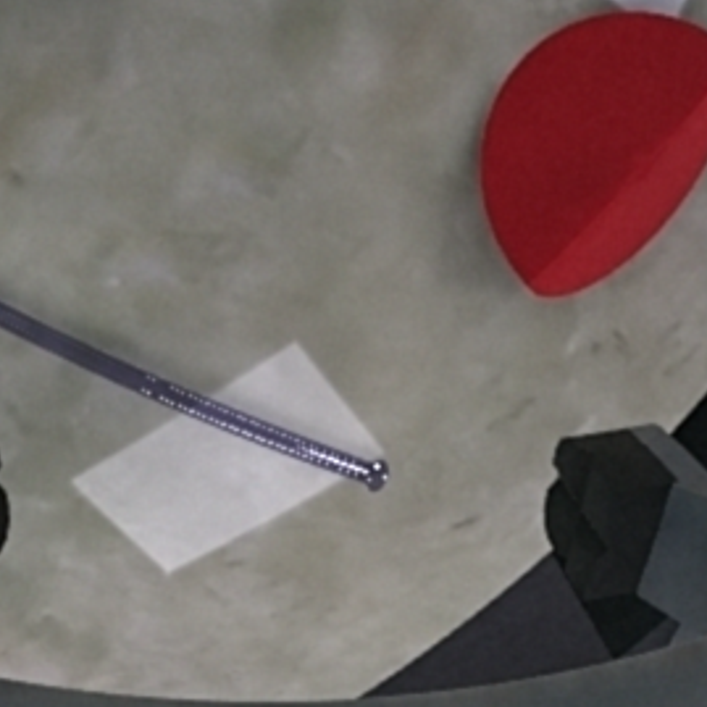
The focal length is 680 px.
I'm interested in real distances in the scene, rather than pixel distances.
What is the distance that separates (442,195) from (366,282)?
0.098ft

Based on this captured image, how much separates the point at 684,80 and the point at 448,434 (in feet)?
0.39

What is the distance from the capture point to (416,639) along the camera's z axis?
247 millimetres

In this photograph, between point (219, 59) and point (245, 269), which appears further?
point (245, 269)

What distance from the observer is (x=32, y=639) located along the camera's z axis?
22.3 cm

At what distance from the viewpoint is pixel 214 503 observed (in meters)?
0.20

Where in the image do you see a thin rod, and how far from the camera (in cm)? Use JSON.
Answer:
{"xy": [30, 324], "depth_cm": 16.1}

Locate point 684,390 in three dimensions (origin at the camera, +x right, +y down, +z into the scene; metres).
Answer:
(0.113, 0.018, 0.217)

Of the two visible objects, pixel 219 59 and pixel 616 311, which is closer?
pixel 219 59

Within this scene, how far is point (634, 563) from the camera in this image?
0.271 ft

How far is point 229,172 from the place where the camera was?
16.0 cm

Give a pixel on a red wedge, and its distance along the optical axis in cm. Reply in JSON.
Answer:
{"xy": [613, 151], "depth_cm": 15.4}

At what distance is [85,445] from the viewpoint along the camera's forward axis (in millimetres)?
188

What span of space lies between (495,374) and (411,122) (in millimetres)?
78

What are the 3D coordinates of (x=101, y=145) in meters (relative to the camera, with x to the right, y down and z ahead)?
(-0.061, -0.049, 0.151)

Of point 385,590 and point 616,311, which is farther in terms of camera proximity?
point 385,590

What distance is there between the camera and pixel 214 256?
0.553 feet

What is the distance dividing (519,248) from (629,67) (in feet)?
0.18

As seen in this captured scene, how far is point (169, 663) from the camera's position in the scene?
23.5 centimetres
